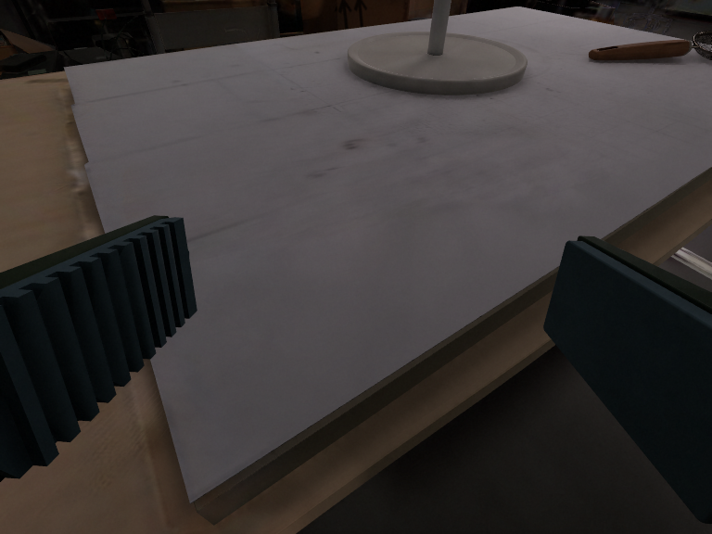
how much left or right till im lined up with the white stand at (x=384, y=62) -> 0.3 inches to the right.
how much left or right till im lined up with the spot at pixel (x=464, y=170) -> 2.5 inches to the right.
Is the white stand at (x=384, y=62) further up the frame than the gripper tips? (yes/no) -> Yes.
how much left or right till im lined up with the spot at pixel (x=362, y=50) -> 0.7 inches to the left.
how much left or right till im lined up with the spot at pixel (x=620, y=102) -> 9.4 inches to the right.
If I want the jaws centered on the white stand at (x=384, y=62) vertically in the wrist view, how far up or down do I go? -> 3.8 inches up.
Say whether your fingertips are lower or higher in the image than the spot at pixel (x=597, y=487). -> Higher.
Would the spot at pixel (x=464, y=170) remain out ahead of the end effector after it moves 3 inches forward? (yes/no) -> Yes.
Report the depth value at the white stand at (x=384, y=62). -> About 15.6 inches.
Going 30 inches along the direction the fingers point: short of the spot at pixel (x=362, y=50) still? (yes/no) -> No.
